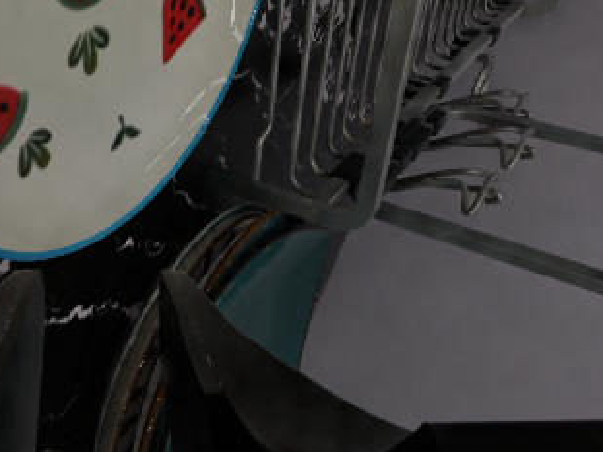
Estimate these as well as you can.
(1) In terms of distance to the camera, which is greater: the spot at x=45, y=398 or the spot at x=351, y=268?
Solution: spot at x=351, y=268
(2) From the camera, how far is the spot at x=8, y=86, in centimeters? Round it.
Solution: 22
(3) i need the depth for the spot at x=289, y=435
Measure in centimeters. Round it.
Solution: 7
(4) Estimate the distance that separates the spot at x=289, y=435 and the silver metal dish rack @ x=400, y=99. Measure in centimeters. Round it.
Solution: 29
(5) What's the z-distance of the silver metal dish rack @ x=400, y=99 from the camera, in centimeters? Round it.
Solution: 34
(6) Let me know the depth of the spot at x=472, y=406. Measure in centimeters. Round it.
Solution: 69
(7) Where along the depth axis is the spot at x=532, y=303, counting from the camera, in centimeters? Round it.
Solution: 70
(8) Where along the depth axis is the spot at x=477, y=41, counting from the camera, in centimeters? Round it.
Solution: 62
